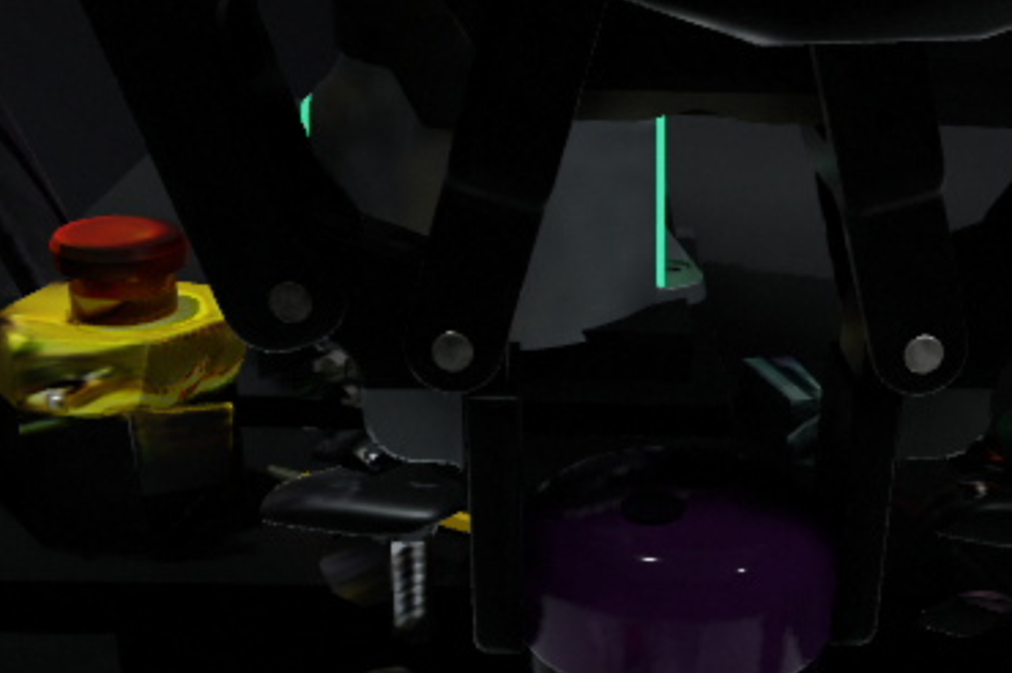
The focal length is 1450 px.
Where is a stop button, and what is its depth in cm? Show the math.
Pixel: (86, 362)
Edge pixels: (105, 216), (111, 549)
Size in the image = √((111 - 105)² + (549 - 216)²) = 333 px
Physical size ≈ 10.9 cm
Distance = focal length × physical size / size in the image = 1450 × 10.9 / 333 = 47.5 cm
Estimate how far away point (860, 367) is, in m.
0.185
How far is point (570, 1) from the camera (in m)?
0.151
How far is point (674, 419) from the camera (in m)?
0.584
